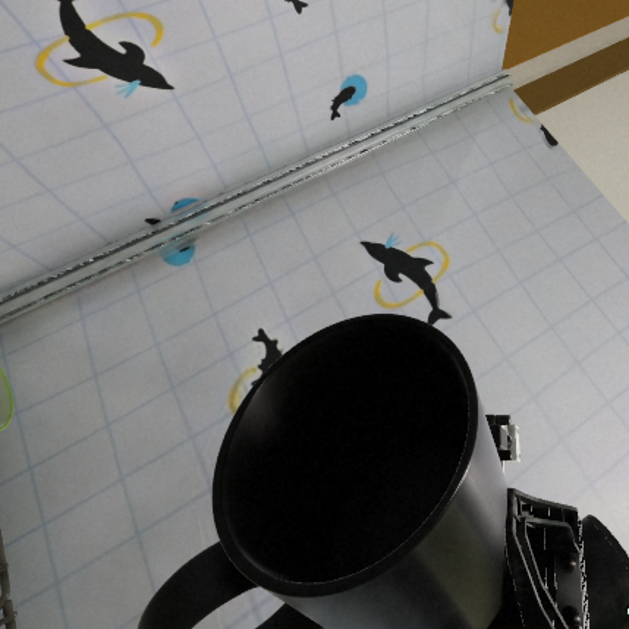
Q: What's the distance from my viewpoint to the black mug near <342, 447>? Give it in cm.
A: 25.1cm
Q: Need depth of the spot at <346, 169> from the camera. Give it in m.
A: 0.937m
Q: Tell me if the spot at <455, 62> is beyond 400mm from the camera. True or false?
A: true
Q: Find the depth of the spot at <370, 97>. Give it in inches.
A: 33.2in
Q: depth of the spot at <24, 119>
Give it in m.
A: 0.669m
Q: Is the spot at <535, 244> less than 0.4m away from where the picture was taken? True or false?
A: false
